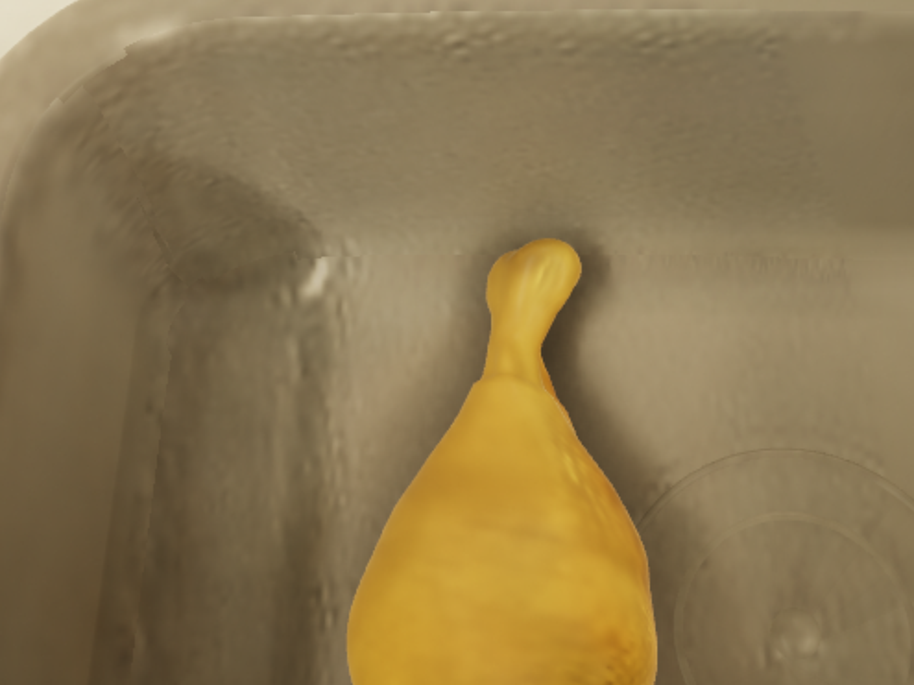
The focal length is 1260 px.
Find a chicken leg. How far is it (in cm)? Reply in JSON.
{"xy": [530, 661], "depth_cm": 16.9}
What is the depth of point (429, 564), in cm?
18.2
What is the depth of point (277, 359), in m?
0.232
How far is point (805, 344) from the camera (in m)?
0.226
